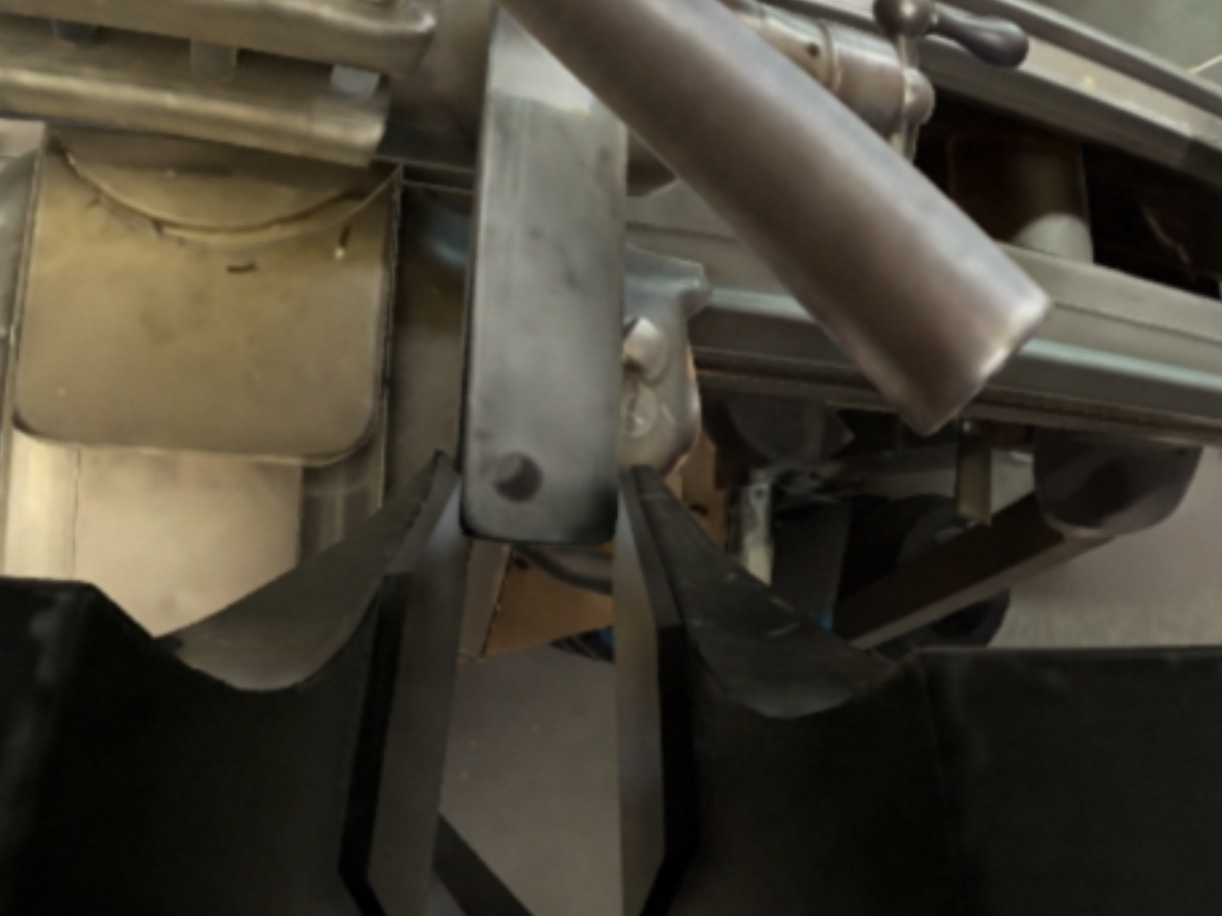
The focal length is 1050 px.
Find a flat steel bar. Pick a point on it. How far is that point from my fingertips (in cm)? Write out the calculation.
Where the fingertips would meet: pixel (539, 454), depth ≈ 14.2 cm
Flat steel bar: pixel (565, 329), depth ≈ 14.0 cm
Forward = object depth - fingertip depth = 14.0 - 14.2 = -0.2 cm
Right of the fingertips ≈ 0.4 cm
Down from the fingertips ≈ -1.7 cm
Straight-line distance = √(forward² + right² + down²) = √((-0.2)² + 0.4² + (-1.7)²) = 1.8 cm
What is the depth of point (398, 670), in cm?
8.8
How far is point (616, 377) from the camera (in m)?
0.142
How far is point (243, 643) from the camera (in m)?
0.077
